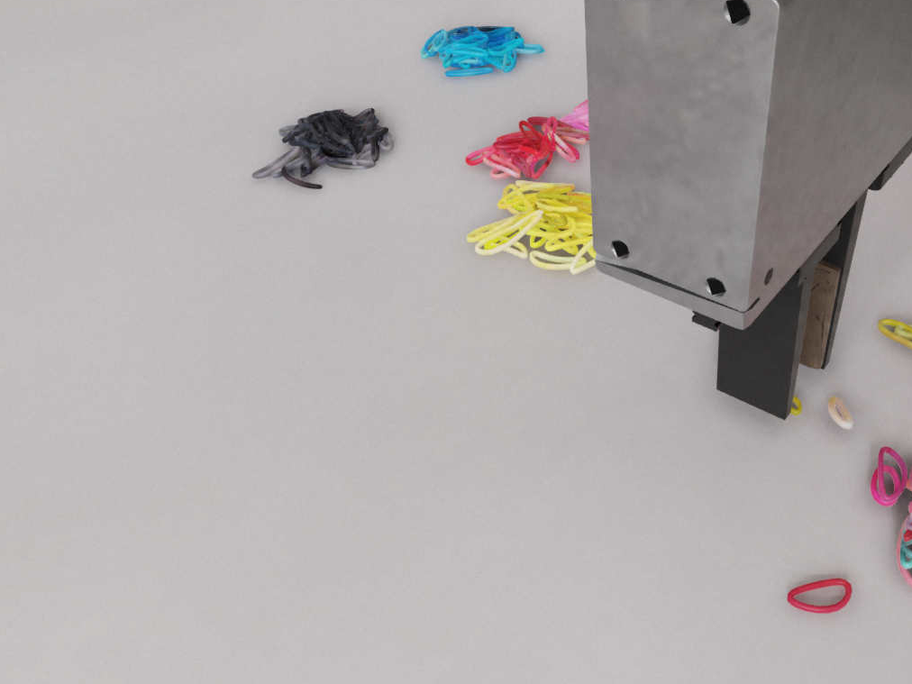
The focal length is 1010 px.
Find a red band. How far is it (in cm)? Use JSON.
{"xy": [790, 599], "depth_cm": 30.2}
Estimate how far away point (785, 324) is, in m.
0.308
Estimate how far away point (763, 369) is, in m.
0.329
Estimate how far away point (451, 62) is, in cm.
54.2
